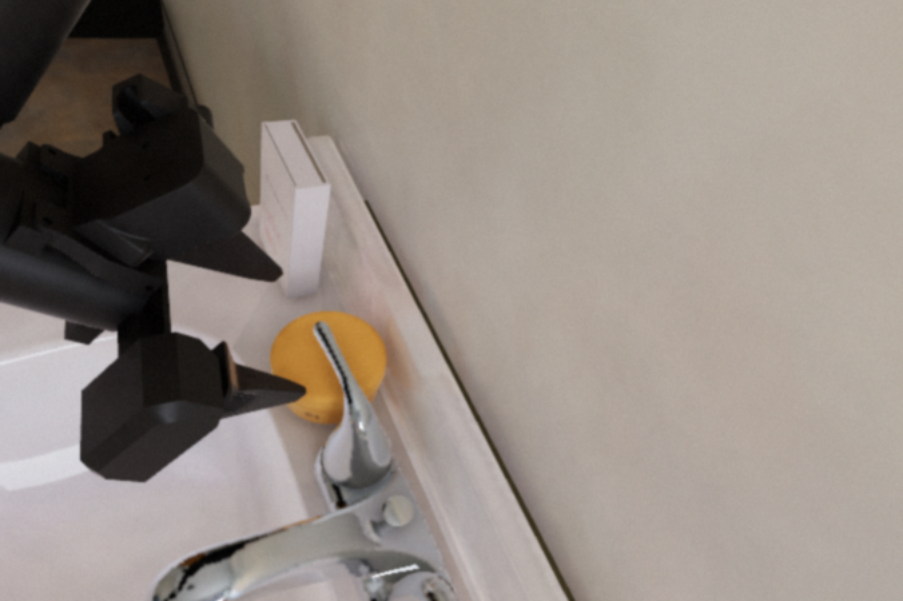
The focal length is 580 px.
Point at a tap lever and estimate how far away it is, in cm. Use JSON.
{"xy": [349, 448], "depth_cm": 33.1}
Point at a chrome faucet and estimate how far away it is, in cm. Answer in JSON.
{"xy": [311, 553], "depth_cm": 28.4}
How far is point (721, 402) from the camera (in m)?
0.187
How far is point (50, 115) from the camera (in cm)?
161.0
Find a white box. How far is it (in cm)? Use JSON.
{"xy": [287, 166], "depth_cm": 37.6}
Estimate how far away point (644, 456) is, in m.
0.229
